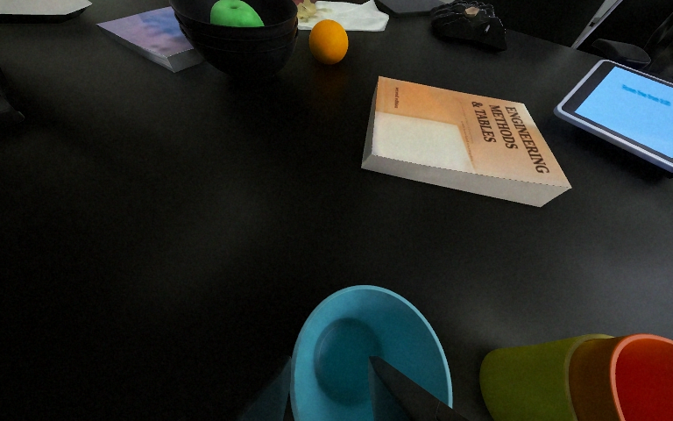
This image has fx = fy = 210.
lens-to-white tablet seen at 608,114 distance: 34.8 cm
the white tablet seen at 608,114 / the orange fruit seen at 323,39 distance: 50.5 cm
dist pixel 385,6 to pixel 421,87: 52.2 cm
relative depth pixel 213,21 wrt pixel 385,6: -35.3 cm
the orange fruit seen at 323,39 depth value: 37.2 cm
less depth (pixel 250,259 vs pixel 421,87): pixel 250,259
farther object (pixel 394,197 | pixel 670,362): pixel 394,197
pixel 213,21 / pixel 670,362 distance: 51.7 cm
